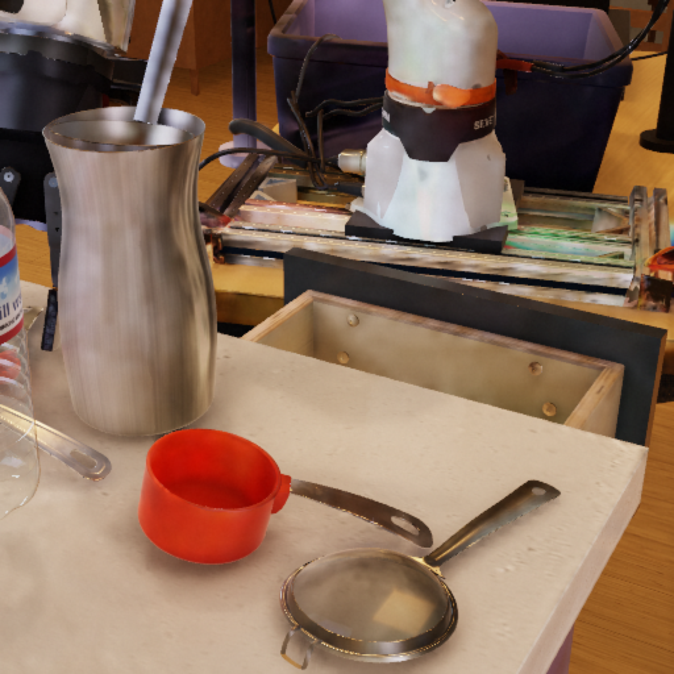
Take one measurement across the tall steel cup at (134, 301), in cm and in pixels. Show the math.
True span ≈ 17.6 cm
Edges: (122, 106), (143, 435)
Span in pixels = √((143 − 122)² + (435 − 106)²) = 330 px
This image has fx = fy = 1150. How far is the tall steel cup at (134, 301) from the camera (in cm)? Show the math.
Depth = focal length × true span ÷ span in pixels = 1150 × 17.6 ÷ 330 = 61.3 cm
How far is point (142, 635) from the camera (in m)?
0.48
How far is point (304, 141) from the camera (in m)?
1.36
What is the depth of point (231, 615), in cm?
49.0
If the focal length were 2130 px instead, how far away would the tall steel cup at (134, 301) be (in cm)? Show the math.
Depth = focal length × true span ÷ span in pixels = 2130 × 17.6 ÷ 330 = 113.6 cm
